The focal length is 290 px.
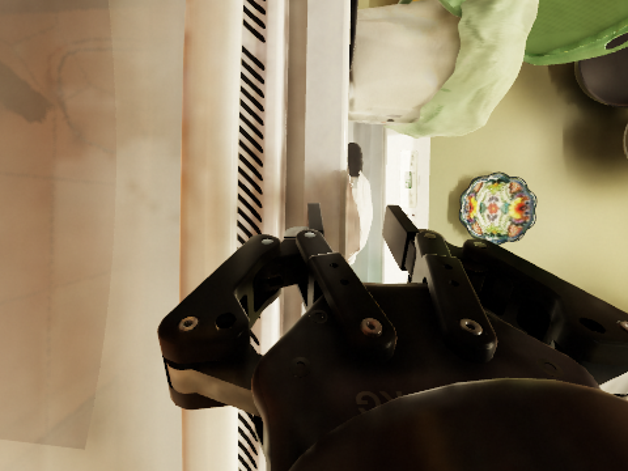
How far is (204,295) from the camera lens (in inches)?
3.47

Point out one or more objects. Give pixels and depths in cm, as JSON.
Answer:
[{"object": "trash can", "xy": [465, 54], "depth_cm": 33.4}]

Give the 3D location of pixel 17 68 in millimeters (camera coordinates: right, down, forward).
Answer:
(-252, -142, 219)

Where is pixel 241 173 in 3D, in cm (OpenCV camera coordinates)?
(-5.8, -5.1, 22.1)

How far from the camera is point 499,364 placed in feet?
0.250

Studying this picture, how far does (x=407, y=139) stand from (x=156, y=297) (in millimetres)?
691

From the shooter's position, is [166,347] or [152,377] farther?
[152,377]

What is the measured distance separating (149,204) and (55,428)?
0.205 m

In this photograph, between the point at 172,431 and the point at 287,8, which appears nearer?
the point at 287,8

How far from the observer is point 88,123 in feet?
0.722

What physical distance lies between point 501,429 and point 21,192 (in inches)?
13.31

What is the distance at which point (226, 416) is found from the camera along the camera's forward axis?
181 mm

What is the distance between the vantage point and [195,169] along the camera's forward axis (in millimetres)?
159

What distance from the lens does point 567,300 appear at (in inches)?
3.71

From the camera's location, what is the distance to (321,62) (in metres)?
0.202

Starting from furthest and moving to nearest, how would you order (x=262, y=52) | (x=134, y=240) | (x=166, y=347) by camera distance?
1. (x=134, y=240)
2. (x=262, y=52)
3. (x=166, y=347)

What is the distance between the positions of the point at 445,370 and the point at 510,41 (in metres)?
0.412

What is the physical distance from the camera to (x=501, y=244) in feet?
2.875
